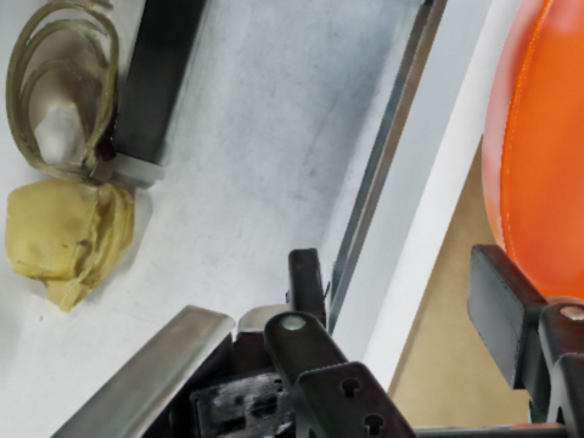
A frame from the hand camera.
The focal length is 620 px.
(1) Need the camera-distance difference: pixel <170, 111> minus pixel <458, 237>.
Solution: 423 millimeters
(2) Is pixel <279, 86> at less than 1100 millimeters from the camera? Write 1 for yes and 0 for no.
Solution: 1
(3) Which of pixel <481, 430> and pixel <578, 259> is at the front, depth-wise?
Solution: pixel <481, 430>
(4) Determine the distance from pixel <302, 344> to pixel <231, 140>.
Solution: 686 millimeters
(5) need distance pixel <481, 430> to pixel <458, 237>
Solution: 205 millimeters
